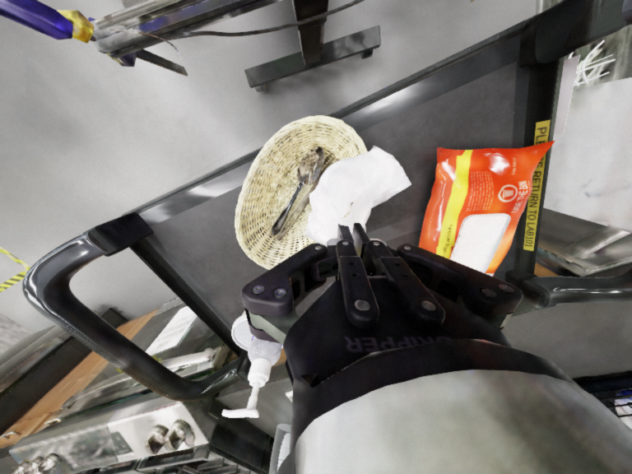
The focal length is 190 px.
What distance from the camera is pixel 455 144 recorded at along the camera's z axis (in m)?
0.278

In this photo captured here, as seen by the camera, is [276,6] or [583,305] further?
[276,6]

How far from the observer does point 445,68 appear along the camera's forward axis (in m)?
0.238

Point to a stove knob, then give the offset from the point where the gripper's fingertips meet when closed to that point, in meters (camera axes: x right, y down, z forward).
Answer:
(154, 445), offset (-0.427, 0.518, 0.294)

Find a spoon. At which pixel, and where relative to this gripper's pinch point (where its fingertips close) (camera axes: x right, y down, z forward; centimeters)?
[308,173], offset (-4.1, -9.3, 11.7)

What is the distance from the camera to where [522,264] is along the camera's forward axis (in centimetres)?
36.4

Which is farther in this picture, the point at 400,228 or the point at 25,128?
the point at 25,128

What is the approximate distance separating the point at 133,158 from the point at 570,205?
5.517ft

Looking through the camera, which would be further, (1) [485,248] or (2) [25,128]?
(2) [25,128]

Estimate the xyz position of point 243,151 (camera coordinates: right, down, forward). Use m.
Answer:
(-0.392, -0.468, 1.025)

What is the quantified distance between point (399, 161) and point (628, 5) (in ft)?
0.690

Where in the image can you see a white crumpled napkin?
[388, 175]

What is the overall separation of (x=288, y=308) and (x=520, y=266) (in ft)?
1.644

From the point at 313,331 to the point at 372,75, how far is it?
1158mm

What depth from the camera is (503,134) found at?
0.272 meters

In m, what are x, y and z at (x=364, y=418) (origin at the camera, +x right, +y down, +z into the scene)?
(0.008, 0.031, 0.032)

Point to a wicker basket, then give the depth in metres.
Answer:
(341,141), 0.245 metres

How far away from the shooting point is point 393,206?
321mm

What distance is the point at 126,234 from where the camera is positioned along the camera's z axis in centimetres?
29.6

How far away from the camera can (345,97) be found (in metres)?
0.916

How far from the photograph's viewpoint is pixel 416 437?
0.027 meters
